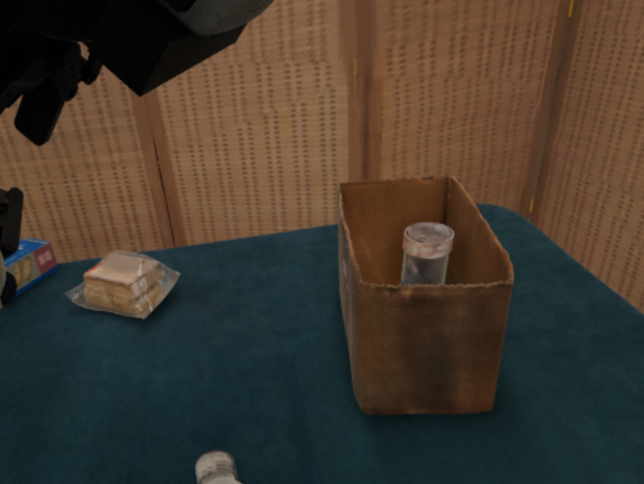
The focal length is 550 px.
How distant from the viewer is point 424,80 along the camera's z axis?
116.4 cm

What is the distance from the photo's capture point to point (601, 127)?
3.957 feet

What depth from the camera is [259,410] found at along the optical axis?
524 mm

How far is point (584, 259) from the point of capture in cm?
129.7

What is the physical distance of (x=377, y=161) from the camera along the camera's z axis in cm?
119.0

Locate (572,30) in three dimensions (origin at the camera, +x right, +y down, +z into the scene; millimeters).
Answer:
(518, -434, 1275)

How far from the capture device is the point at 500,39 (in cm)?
120.9

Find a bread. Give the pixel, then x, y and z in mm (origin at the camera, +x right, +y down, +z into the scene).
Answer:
[111,277], at (-270, 48, 675)

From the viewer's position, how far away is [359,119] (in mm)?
1130

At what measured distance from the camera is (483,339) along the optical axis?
0.471m

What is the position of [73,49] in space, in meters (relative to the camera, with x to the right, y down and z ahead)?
(-0.125, -0.094, 0.273)

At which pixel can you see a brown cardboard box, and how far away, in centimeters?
(459, 324), 46.2 centimeters
